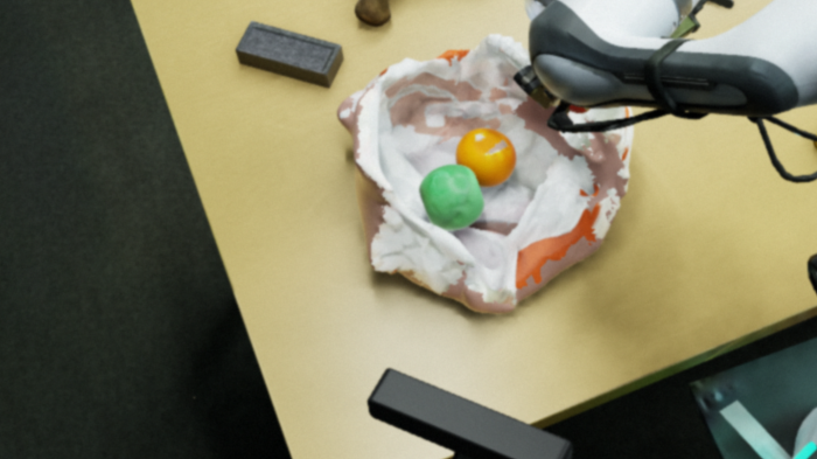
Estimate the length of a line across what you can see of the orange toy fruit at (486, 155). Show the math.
True size ≈ 7.4 cm
Opposite edges: (464, 134), (509, 177)
Size in pixels = √((509 - 464)² + (177 - 134)²) = 62 px
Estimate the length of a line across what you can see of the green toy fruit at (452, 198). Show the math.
True size ≈ 7.7 cm
Opposite edges: (441, 165), (462, 228)
Size in pixels = √((462 - 441)² + (228 - 165)²) = 66 px
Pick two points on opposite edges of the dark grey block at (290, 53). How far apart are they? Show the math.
True size ≈ 13.0 cm
Opposite edges: (240, 40), (339, 67)
Size in pixels = √((339 - 240)² + (67 - 40)²) = 103 px
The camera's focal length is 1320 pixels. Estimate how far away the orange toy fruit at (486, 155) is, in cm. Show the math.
Distance = focal length · true size / size in pixels = 1320 · 7.4 / 62 = 157.5 cm
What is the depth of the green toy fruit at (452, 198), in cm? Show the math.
Distance = focal length · true size / size in pixels = 1320 · 7.7 / 66 = 154.0 cm
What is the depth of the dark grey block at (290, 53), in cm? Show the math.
Distance = focal length · true size / size in pixels = 1320 · 13.0 / 103 = 166.6 cm
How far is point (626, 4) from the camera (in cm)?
110.2
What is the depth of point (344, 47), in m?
1.717
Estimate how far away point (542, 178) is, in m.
1.606
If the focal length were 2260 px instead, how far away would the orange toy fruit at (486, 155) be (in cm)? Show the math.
Distance = focal length · true size / size in pixels = 2260 · 7.4 / 62 = 269.7 cm
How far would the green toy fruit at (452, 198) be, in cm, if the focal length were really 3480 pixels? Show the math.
Distance = focal length · true size / size in pixels = 3480 · 7.7 / 66 = 406.0 cm
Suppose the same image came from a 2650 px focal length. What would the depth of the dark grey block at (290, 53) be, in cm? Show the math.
Distance = focal length · true size / size in pixels = 2650 · 13.0 / 103 = 334.5 cm
